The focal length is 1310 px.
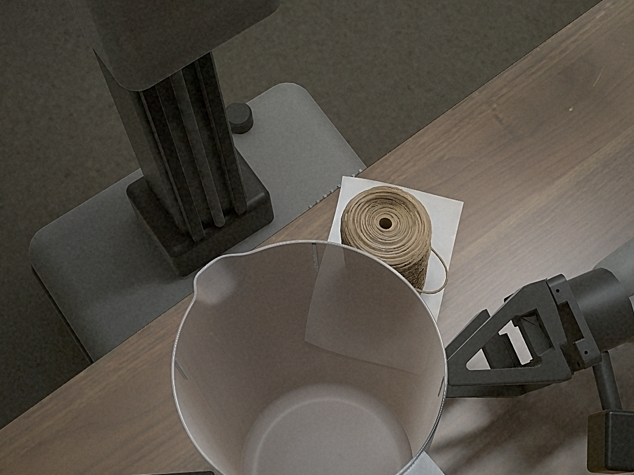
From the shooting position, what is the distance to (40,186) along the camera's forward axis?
2090 millimetres

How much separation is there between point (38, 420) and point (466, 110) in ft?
1.443

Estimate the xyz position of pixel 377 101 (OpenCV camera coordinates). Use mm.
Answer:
(97, -220, 2119)

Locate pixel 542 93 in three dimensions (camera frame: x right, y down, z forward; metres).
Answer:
(0.195, -0.124, 1.129)

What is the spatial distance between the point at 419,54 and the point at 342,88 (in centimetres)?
14.0

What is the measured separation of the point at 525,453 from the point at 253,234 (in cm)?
87.7

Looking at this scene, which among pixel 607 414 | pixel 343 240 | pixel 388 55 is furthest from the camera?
pixel 388 55

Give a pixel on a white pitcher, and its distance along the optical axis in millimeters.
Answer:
[319, 394], 1031 millimeters

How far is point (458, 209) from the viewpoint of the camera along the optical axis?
1.089 metres

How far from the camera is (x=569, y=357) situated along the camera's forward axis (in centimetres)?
91.3

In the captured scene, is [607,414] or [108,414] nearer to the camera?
[607,414]

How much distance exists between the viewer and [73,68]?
7.128 ft

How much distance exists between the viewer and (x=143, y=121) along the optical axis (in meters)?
1.445

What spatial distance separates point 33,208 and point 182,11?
106.4 centimetres

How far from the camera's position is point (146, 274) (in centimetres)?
181.6

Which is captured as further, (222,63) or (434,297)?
(222,63)

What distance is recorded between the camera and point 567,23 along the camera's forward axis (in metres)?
2.158

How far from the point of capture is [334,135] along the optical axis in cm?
189.6
